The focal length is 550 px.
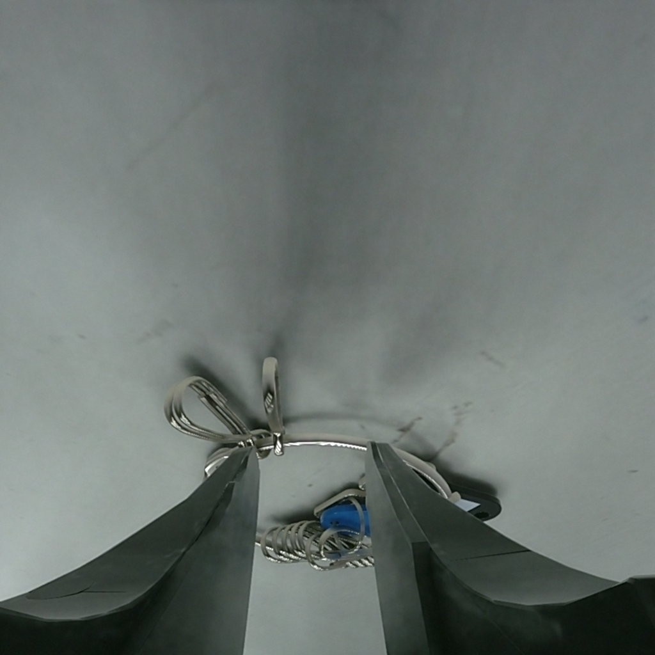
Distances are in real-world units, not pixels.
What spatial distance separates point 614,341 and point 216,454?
11.6cm

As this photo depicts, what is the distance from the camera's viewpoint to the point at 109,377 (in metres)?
0.143

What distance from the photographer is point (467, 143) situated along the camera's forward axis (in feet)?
0.333

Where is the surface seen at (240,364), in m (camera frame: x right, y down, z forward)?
(-0.022, 0.010, 0.142)

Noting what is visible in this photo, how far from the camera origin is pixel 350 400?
0.154m

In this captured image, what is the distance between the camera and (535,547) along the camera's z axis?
229 millimetres

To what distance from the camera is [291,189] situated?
107 millimetres

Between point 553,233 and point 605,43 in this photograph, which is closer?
point 605,43

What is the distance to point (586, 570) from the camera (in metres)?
0.249

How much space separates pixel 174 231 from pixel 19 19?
43mm

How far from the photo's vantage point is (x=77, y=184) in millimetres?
104

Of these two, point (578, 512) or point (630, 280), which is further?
point (578, 512)

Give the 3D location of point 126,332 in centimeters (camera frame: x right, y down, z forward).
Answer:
(-4.8, 0.1, 13.2)

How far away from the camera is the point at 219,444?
0.167 m

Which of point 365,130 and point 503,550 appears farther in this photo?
point 365,130

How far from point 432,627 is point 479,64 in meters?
0.087

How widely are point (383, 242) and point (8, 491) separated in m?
0.153
